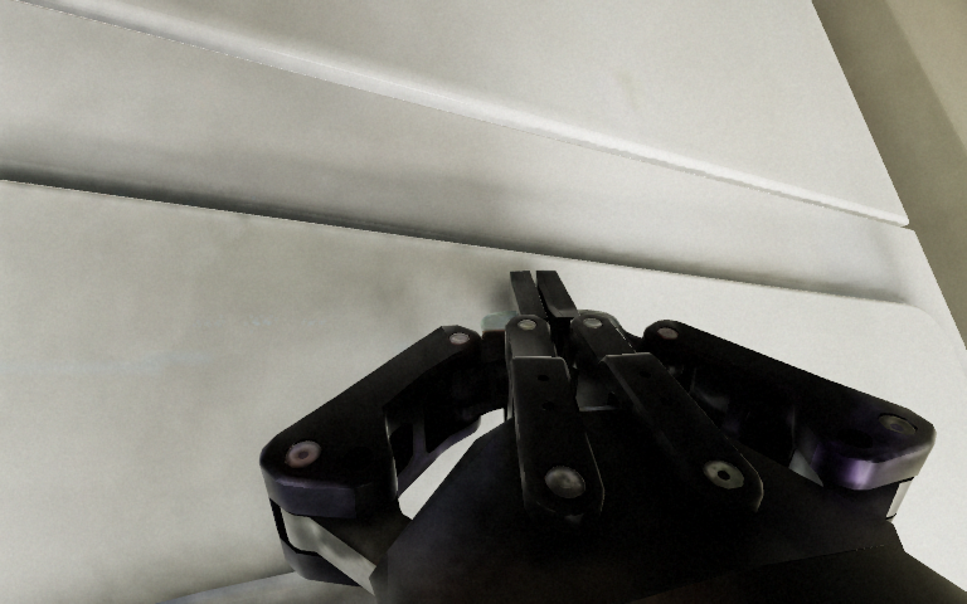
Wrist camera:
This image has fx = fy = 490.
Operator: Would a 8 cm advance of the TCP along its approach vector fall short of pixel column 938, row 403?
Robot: Nope
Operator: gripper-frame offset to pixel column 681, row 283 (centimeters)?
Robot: Right 7.4 cm, down 1.3 cm, forward 3.3 cm
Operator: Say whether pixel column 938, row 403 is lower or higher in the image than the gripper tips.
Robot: Lower
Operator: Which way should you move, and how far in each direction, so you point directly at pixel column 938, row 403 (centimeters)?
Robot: Right 22.8 cm, down 8.7 cm
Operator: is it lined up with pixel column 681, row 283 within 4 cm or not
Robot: Nope
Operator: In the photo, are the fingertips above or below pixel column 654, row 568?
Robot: Above
